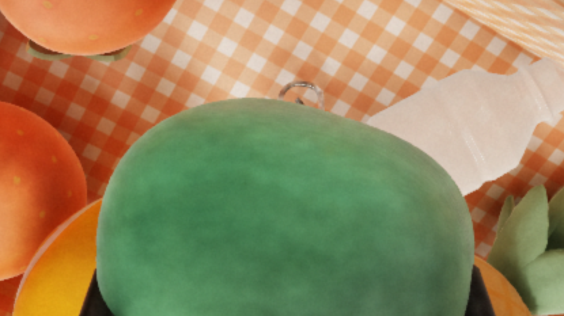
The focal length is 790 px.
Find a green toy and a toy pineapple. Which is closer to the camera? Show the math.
Green toy: pixel (333, 271), depth ≈ 9.9 cm
Toy pineapple: pixel (530, 236), depth ≈ 24.2 cm
Depths: 9.9 < 24.2
Answer: green toy
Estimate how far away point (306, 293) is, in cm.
9.9
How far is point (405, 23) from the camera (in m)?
0.245
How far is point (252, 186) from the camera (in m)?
0.105
